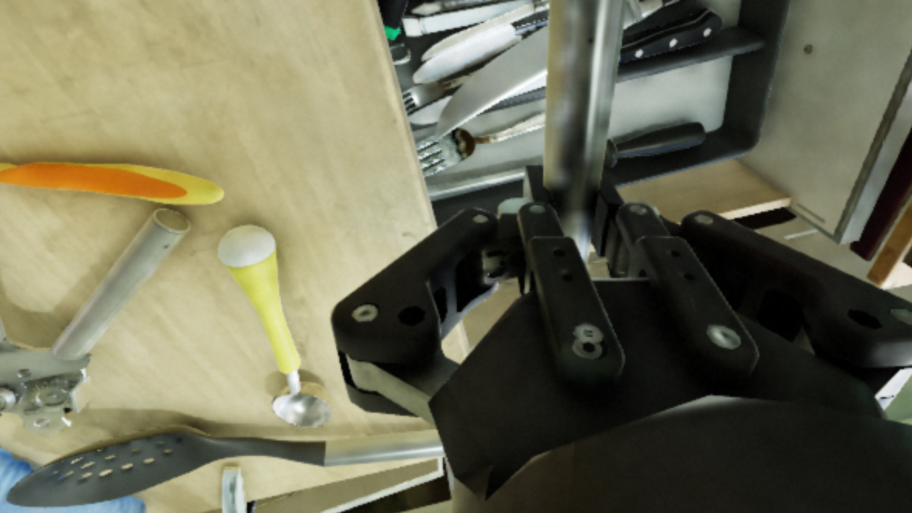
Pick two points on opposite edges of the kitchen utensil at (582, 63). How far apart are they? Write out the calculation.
True size ≈ 2.1 cm
Edges: (547, 58), (617, 68)
Apparent size = √((617 - 547)² + (68 - 58)²) = 71 px
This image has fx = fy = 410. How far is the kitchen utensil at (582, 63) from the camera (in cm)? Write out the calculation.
Depth = focal length × true size / apparent size = 410 × 2.1 / 71 = 12.1 cm
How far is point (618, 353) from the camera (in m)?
0.073
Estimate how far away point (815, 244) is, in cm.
107.9
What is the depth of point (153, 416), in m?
0.314
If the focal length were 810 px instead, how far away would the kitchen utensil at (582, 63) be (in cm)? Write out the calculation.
Depth = focal length × true size / apparent size = 810 × 2.1 / 71 = 24.0 cm
